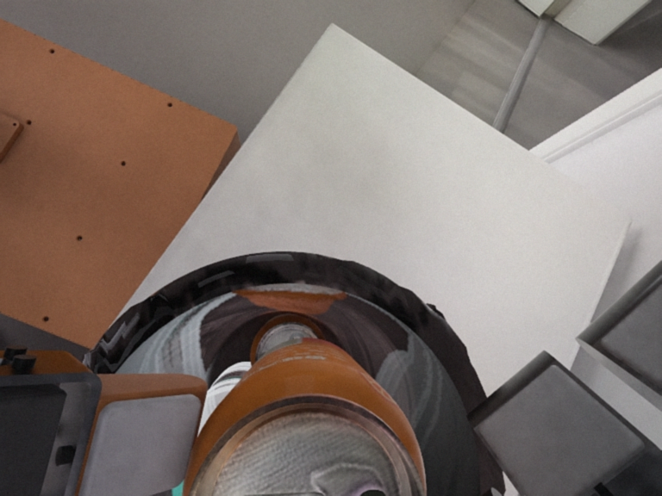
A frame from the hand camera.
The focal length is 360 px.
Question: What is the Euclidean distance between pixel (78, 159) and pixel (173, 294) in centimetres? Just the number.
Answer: 83.4

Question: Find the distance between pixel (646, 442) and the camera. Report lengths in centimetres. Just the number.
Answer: 7.4

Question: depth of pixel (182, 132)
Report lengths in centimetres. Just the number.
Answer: 84.4

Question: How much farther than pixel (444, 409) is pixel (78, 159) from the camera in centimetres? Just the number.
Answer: 61.1

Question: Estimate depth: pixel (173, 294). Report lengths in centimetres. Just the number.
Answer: 16.0

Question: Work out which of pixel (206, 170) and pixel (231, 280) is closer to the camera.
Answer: pixel (231, 280)

